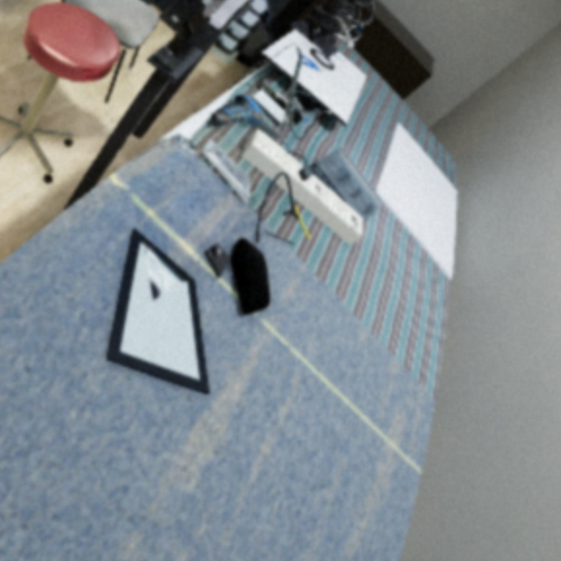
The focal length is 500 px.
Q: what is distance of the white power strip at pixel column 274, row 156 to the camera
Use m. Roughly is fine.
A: Looks like 1.3 m.
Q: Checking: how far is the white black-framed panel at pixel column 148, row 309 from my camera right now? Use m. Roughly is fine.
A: About 0.8 m from the camera.
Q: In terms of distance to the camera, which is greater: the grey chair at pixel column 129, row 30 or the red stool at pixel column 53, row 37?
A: Farther: the grey chair
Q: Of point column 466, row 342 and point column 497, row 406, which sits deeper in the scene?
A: Point column 466, row 342, it's more distant.
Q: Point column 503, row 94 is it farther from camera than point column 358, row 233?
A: yes
